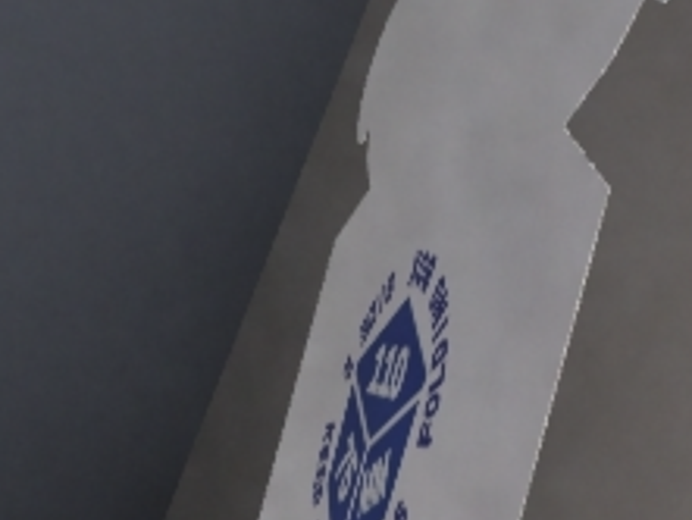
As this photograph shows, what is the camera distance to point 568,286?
0.624 ft

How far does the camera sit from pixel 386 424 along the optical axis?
10.11 inches

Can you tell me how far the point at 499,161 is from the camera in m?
0.24

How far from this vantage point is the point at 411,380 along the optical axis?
0.818 ft

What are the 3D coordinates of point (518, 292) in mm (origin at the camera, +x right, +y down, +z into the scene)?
(27, 5, 209)

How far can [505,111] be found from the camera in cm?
24.2

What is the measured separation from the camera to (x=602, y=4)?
0.21m

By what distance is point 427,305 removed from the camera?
0.25m

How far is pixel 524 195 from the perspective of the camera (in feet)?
0.72

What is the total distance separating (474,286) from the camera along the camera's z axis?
230mm
